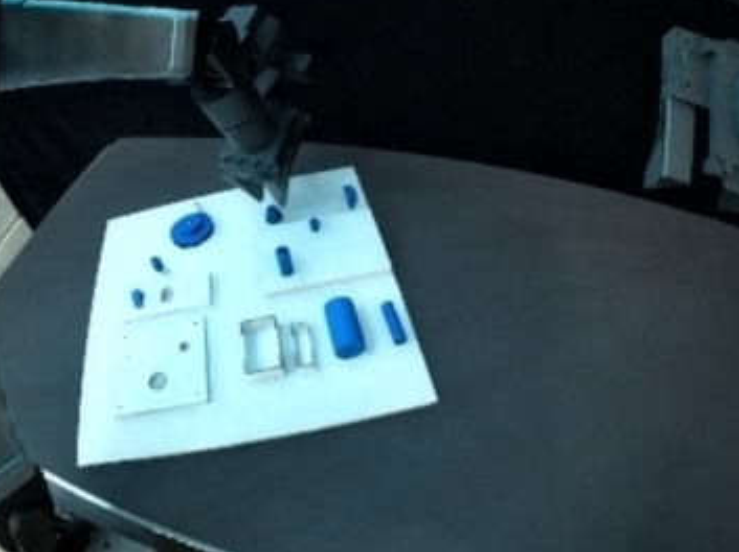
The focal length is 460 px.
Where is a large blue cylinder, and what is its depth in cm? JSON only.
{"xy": [340, 316], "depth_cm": 46.9}
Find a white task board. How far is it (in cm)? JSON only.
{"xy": [204, 375], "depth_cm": 46.5}
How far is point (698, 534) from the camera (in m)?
0.328
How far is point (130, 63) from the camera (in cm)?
27.4
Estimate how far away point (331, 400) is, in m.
0.450
